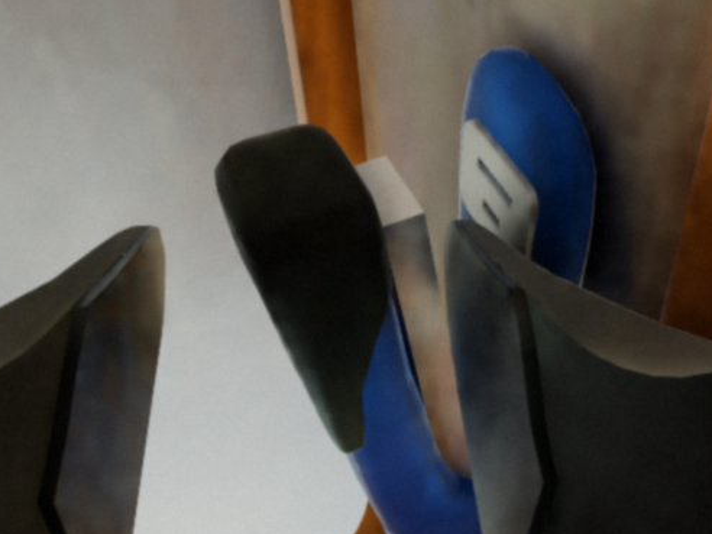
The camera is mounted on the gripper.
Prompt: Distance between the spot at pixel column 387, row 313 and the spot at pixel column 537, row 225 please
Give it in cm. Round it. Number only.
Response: 3

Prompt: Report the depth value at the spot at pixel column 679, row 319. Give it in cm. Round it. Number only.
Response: 11

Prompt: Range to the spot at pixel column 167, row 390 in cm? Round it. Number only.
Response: 34

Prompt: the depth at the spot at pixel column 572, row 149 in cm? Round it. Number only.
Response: 12

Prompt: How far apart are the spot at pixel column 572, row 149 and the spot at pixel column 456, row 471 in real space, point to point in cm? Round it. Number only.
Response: 10

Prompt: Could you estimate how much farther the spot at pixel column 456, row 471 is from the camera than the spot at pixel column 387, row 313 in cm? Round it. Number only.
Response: 6

